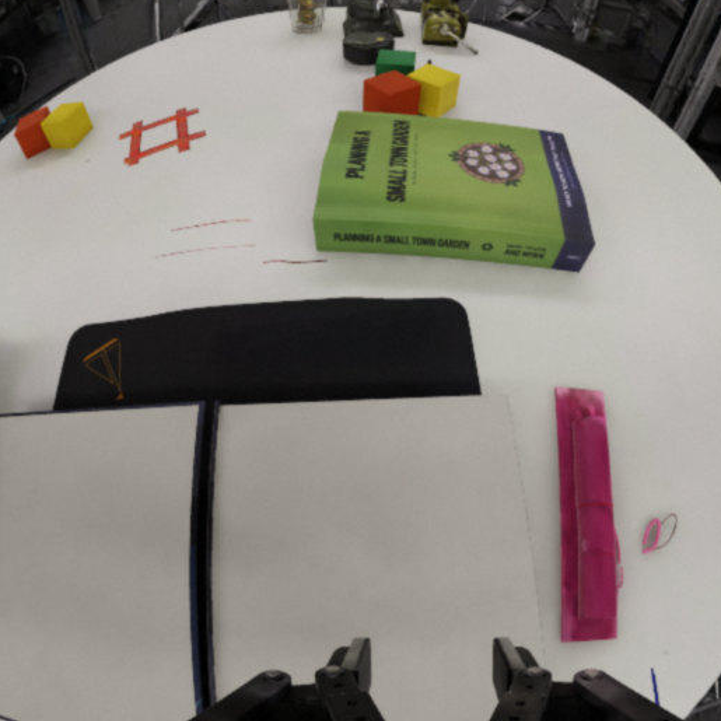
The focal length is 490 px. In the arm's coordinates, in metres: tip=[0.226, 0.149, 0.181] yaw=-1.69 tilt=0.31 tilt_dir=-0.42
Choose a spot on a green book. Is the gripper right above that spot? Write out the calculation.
Green book: at (385, 164)
Spot straight below the gripper: (416, 644)
Gap right in the picture: about -0.031 m
Gap up in the picture: about 0.394 m
Picture right, in the arm's axes = (cos(yaw), sin(yaw)) = (cos(-1.69), sin(-1.69)) = (-0.119, -0.993)
Picture up, in the arm's axes = (-sin(yaw), cos(yaw)) = (0.993, -0.119)
Move = gap right * picture right + gap up * picture up = -0.031 * (-0.119, -0.993) + 0.394 * (0.993, -0.119) = (0.395, -0.016) m
Goal = tip + move = (0.226, 0.149) + (0.395, -0.016) = (0.621, 0.133) m
Distance to move = sqrt(0.395^2 + (-0.016)^2) = 0.395 m
Lined up (within 0.02 m)? 0.395 >= 0.02, so no
